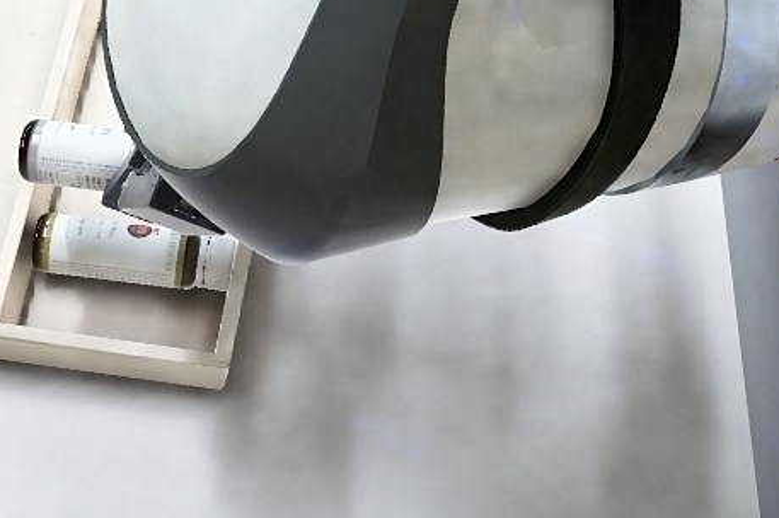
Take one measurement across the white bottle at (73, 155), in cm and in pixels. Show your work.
Real size ≈ 2.3 cm
Opposite edges: (70, 187), (78, 124)
Size in pixels = √((78 - 70)² + (187 - 124)²) = 64 px
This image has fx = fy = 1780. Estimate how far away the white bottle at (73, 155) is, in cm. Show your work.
Distance = focal length × real size / size in pixels = 1780 × 2.3 / 64 = 64.0 cm
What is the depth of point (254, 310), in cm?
73.1
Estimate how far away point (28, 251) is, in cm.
71.3
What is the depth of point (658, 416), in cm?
73.6
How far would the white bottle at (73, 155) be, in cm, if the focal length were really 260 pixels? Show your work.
Distance = focal length × real size / size in pixels = 260 × 2.3 / 64 = 9.3 cm
